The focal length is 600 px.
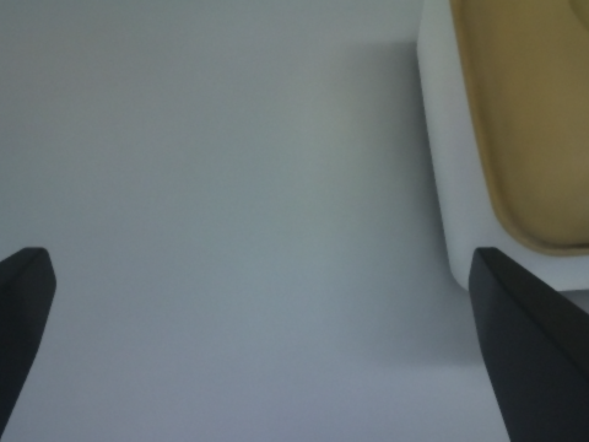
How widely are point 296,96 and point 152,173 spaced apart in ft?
0.412

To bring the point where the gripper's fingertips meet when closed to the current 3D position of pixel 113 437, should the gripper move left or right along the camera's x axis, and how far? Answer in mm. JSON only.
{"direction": "left", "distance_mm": 107}

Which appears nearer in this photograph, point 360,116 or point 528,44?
point 528,44

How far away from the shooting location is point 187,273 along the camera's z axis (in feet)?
1.368

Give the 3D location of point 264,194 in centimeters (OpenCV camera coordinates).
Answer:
(-2.2, -1.9, 43.8)

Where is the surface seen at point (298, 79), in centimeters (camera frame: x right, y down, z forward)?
(0.3, -11.2, 47.4)

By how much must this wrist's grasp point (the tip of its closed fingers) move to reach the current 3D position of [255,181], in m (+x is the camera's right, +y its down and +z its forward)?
(-0.022, -0.039, 0.317)

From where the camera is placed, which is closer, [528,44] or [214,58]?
[528,44]

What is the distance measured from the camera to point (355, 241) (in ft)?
1.396

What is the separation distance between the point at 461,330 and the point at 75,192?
0.956 feet

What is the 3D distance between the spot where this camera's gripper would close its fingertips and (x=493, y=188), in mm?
197

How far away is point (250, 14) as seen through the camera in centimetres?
49.6

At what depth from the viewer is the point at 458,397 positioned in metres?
0.387

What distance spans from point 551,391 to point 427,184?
1.181 ft

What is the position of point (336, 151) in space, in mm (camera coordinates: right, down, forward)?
(32, -52, 451)

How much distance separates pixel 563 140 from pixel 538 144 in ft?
0.035

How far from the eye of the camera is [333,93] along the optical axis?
1.539ft

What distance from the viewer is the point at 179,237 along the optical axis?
1.398 feet

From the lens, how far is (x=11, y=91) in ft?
1.539

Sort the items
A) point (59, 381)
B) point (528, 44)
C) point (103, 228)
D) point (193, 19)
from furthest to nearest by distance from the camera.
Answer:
point (193, 19) → point (103, 228) → point (59, 381) → point (528, 44)

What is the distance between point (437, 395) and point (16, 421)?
0.884 feet

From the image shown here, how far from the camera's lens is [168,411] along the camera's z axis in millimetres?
384

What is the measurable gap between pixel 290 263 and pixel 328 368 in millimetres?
77

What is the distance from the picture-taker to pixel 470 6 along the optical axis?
0.319m

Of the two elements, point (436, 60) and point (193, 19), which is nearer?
point (436, 60)

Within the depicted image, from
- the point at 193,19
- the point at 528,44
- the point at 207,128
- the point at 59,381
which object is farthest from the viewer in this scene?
the point at 193,19

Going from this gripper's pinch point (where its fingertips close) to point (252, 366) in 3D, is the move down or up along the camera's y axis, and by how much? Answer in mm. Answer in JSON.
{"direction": "down", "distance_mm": 86}
